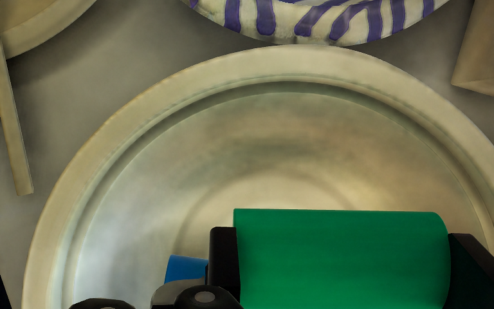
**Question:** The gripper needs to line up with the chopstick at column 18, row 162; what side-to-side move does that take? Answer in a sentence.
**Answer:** I'd say 103 mm left.

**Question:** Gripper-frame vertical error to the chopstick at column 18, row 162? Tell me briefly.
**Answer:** 14 mm up relative to the gripper axis.

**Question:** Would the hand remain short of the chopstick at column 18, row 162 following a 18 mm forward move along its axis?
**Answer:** yep

